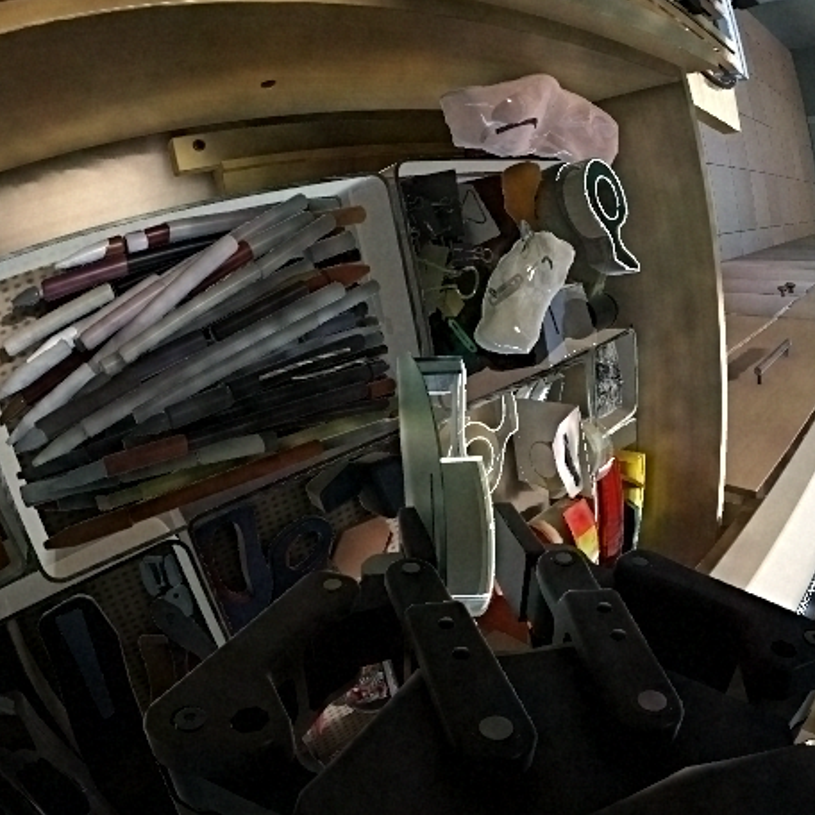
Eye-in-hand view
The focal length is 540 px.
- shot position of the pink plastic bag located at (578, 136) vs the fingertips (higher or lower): higher
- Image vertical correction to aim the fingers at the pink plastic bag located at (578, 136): up
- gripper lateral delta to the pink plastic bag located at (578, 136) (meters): right: 0.129
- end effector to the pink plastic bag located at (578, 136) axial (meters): 0.208
